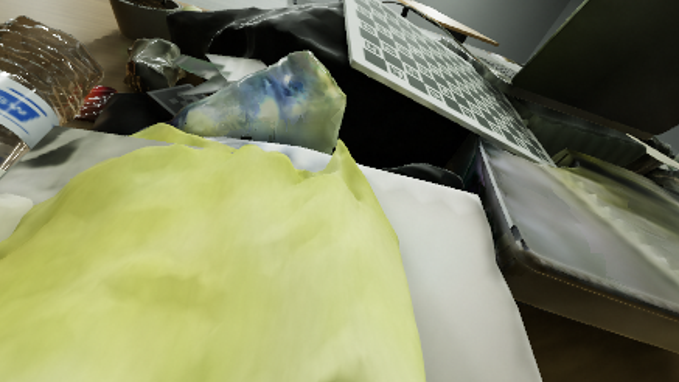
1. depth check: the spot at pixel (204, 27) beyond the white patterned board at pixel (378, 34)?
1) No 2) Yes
2) Yes
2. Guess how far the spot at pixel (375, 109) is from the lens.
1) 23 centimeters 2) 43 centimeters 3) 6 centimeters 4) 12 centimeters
1) 23 centimeters
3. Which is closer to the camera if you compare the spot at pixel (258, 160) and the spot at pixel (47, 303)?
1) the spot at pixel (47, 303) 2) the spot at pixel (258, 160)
1) the spot at pixel (47, 303)
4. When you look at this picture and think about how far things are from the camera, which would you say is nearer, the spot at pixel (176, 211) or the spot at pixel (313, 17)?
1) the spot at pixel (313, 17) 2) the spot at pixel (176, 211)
2) the spot at pixel (176, 211)
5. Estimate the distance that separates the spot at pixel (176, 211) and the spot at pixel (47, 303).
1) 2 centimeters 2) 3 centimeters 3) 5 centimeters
3) 5 centimeters
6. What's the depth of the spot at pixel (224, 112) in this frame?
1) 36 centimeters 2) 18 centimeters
2) 18 centimeters
